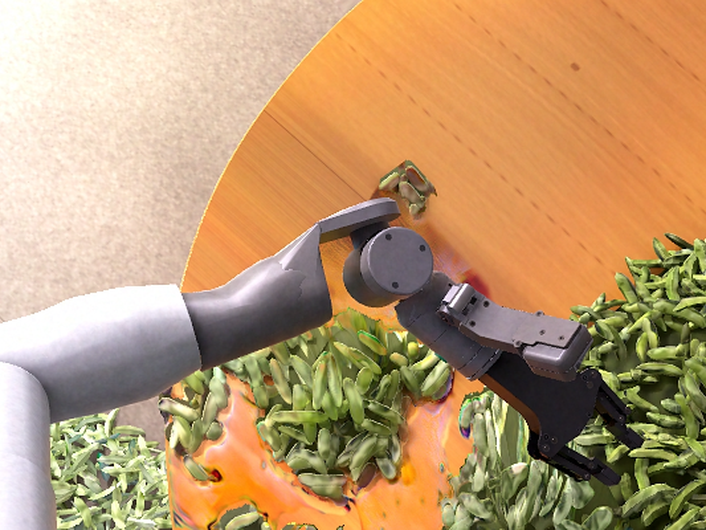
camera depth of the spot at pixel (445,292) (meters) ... 1.11
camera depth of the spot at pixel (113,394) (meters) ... 1.04
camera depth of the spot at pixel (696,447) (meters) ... 1.30
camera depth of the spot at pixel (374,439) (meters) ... 1.33
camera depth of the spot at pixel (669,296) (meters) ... 1.40
